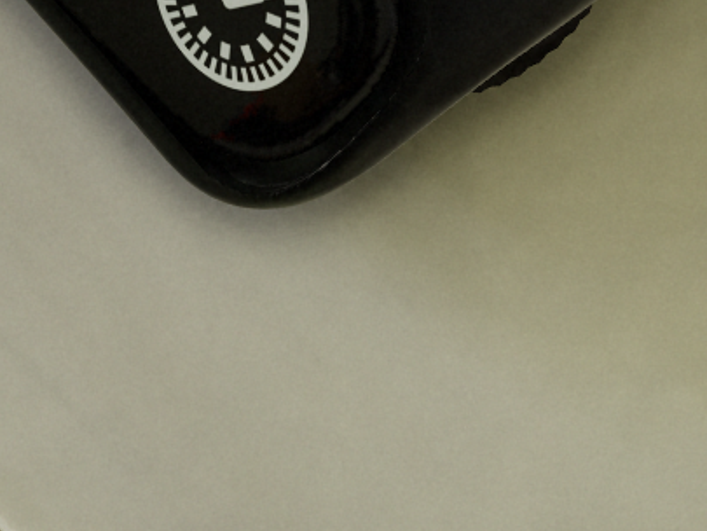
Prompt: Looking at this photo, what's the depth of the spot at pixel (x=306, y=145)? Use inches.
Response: 5.3 inches.

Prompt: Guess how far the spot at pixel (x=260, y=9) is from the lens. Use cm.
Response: Somewhere near 12.7 centimetres.

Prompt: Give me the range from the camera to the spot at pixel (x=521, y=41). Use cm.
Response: 12.9 centimetres from the camera.

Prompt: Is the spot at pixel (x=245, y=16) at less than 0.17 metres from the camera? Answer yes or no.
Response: Yes.

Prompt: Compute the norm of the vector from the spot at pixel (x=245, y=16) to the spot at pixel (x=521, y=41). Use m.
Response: Somewhere around 0.028 metres.

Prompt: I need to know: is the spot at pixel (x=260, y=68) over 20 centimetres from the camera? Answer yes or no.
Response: No.

